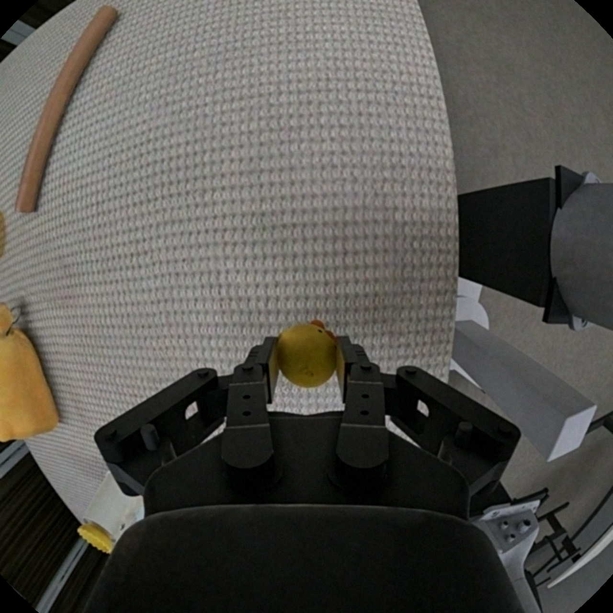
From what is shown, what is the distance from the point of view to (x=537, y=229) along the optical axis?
22.3 cm

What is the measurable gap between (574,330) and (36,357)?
677 mm

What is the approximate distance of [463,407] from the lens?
0.261 ft

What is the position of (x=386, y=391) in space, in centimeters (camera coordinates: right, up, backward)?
(3.2, -3.4, -10.6)

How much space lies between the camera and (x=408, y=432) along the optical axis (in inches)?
3.96

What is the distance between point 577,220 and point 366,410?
11.19 inches

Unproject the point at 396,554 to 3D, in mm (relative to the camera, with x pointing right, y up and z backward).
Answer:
(9, -25, -20)

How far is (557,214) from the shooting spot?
19.4 cm

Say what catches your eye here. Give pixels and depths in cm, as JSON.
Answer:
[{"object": "brown stick", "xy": [24, 195], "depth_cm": 18.2}, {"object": "small yellow toy chick", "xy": [306, 344], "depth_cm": 14.2}]

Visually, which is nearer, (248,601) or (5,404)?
(248,601)

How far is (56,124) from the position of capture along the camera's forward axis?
17.7 centimetres

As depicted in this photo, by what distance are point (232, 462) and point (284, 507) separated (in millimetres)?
32

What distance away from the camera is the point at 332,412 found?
8.7cm

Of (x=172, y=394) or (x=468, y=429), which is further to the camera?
(x=172, y=394)

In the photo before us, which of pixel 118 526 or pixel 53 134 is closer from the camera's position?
pixel 53 134

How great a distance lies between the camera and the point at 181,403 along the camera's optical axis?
8.9 centimetres

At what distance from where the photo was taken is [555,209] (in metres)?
0.198

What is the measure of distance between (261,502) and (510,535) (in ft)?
1.656
